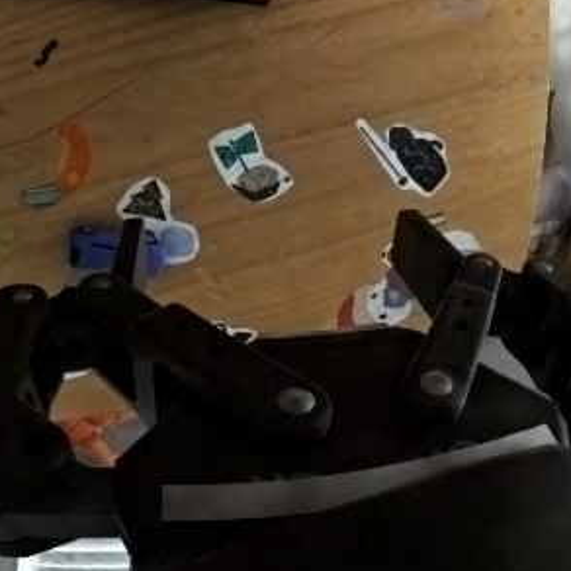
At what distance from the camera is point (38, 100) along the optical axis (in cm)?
23.2

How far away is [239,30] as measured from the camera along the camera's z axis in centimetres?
23.7

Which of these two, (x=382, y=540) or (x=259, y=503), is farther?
(x=259, y=503)

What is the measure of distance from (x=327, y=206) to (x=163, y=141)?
0.126 meters

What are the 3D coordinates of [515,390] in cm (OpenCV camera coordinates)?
(4.5, 2.3, 8.6)

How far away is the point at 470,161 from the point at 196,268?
0.224 m

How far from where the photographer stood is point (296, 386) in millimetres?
78

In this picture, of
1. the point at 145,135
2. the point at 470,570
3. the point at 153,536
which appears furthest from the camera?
the point at 145,135

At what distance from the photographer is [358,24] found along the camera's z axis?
0.826ft

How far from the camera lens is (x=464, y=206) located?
0.372 m

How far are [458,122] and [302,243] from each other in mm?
146

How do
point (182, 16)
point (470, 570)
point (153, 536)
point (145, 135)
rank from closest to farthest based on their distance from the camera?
point (470, 570), point (153, 536), point (182, 16), point (145, 135)

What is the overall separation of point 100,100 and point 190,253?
0.127 meters

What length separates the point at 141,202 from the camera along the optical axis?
0.968 feet

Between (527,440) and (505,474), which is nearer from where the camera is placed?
(505,474)

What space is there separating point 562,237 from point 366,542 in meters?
1.386

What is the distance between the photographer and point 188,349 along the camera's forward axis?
0.084 m

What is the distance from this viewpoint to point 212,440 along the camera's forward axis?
76 mm

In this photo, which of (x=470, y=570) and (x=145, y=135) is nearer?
(x=470, y=570)

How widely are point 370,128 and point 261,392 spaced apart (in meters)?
0.262

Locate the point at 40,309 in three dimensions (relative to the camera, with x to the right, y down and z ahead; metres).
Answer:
(-0.053, 0.008, 0.096)

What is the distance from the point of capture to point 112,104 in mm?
247

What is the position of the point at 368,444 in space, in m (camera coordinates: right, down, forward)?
(0.014, 0.027, 0.077)
